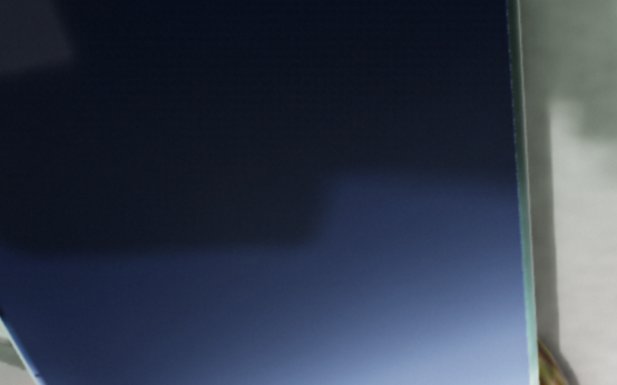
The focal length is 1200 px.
| pixel column 525, row 287 minus pixel column 496, row 66 depth (mm) | 34 |
| pixel column 215, row 100 observed depth (mm) | 153 |
| more distant: pixel column 135, row 31 or pixel column 141, row 325 | pixel column 141, row 325 |
| pixel column 389, row 77 depth from viewpoint (mm) | 151 |
| pixel column 569, row 379 camera range (mm) | 238 |
